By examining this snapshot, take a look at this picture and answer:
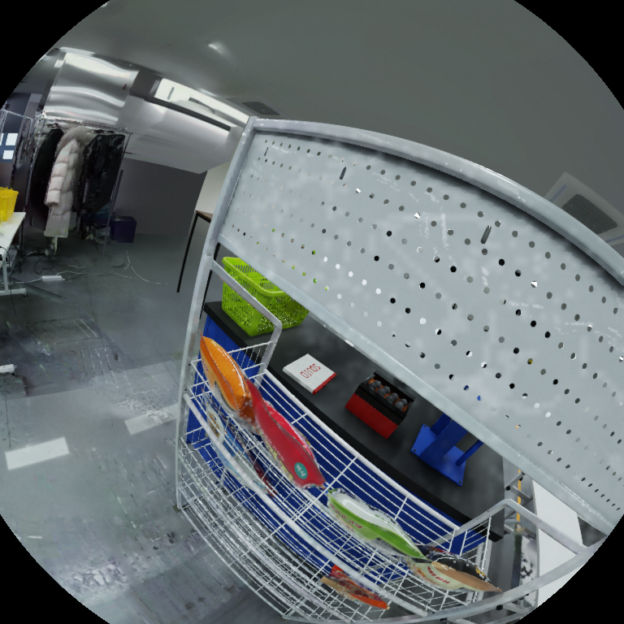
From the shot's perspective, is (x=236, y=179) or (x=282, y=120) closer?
(x=282, y=120)

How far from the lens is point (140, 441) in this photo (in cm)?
104.8

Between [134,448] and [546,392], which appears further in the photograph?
[134,448]

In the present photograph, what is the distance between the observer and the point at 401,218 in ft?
0.66

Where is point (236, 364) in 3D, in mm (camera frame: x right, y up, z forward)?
(-132, -91, 427)

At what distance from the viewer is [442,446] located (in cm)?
54.2

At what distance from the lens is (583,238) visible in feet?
0.33

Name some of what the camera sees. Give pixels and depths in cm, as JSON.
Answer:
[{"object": "roller", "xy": [446, 463], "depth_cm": 57.7}, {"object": "white box", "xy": [321, 374], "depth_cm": 76.3}, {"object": "stove", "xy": [371, 407], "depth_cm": 63.1}, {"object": "snack rack", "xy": [582, 249], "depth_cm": 10.9}, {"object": "shrimp snack bag", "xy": [437, 570], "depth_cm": 17.8}, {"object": "green chip snack bag", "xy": [390, 539], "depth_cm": 21.2}]

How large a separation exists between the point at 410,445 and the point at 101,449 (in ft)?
4.68

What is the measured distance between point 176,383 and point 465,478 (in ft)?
5.59

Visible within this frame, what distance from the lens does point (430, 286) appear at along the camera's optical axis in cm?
19.3

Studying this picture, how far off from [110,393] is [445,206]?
1.79 m

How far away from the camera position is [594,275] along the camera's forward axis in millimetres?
106

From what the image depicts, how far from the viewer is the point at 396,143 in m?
0.18

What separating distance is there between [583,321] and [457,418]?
13.6 centimetres

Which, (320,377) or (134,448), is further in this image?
(134,448)

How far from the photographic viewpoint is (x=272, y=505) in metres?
0.35

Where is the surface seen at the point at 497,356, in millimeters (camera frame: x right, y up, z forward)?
(146, -35, 163)
